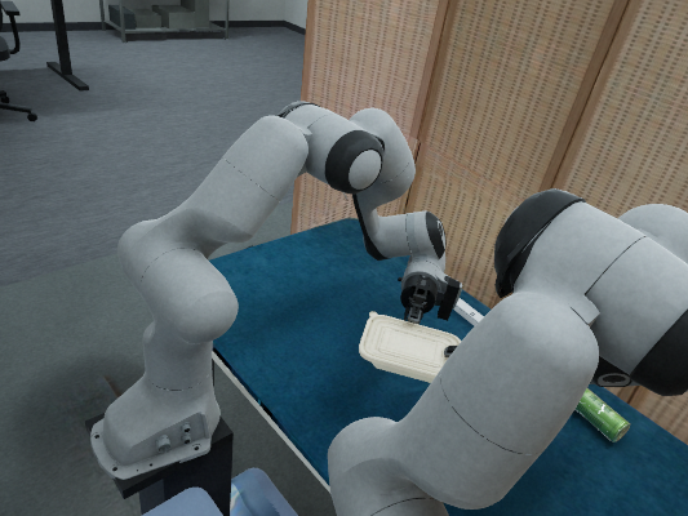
Range to the light green cylinder at pixel <600, 409>?
1146 mm.
Please report the distance between the lens and the cream food container at pixel <386, 350>.
967 mm.
the depth at point <615, 458>?
1107 mm.
Point <593, 466>: more than 2600 mm from the lens or not?
No.
